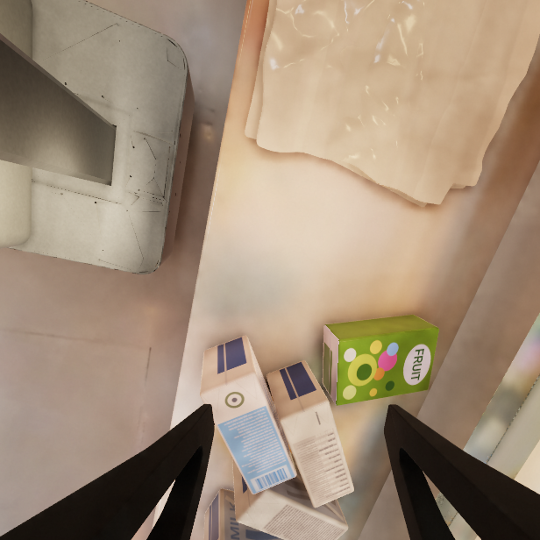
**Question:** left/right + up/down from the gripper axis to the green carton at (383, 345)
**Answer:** 74 mm right and 38 mm down

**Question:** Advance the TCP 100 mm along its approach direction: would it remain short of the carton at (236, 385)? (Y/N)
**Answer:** N

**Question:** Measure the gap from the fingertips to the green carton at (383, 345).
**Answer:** 146 mm

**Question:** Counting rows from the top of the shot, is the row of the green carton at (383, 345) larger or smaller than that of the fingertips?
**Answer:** smaller

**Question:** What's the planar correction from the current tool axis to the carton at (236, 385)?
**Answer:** 38 mm left and 37 mm down

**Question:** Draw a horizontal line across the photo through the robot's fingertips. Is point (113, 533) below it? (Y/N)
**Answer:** Y

